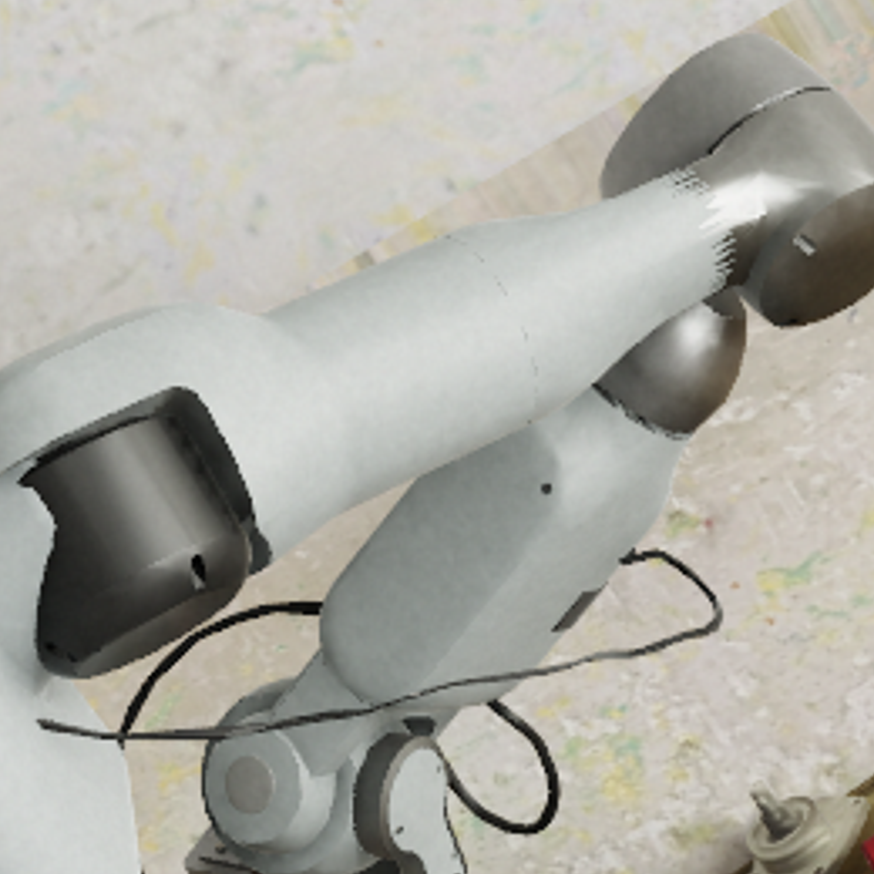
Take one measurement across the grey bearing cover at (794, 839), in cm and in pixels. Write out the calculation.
Actual size ≈ 6.0 cm
Edge pixels: (746, 838), (857, 842)
Size in pixels = sqrt((857 - 746)^2 + (842 - 838)^2) = 111 px
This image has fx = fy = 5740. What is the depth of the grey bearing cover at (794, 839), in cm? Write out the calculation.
Distance from the camera = focal length * actual size / size in pixels = 5740 * 6.0 / 111 = 310.3 cm
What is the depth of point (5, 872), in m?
2.276
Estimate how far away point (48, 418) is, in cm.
228.0
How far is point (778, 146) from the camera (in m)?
2.439
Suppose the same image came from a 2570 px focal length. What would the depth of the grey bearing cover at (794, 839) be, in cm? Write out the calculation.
Distance from the camera = focal length * actual size / size in pixels = 2570 * 6.0 / 111 = 138.9 cm
